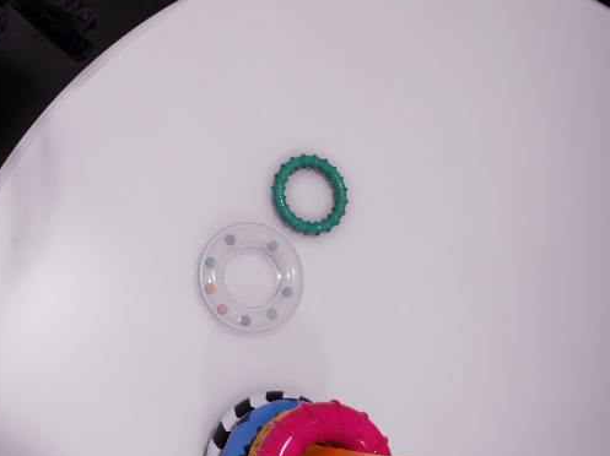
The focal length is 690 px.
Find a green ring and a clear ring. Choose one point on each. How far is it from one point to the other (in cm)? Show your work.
Green ring: at (332, 174), depth ≈ 53.2 cm
Clear ring: at (230, 239), depth ≈ 48.8 cm
Difference in the image plane ≈ 9.7 cm
Depth difference = 53.2 − 48.8 = 4.4 cm
Total distance = √(difference in the image plane² + depth difference²) = √(9.7² + 4.4²) = 10.7 cm
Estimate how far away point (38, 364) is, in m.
0.464
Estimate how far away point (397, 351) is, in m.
0.549
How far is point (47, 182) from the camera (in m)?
0.475
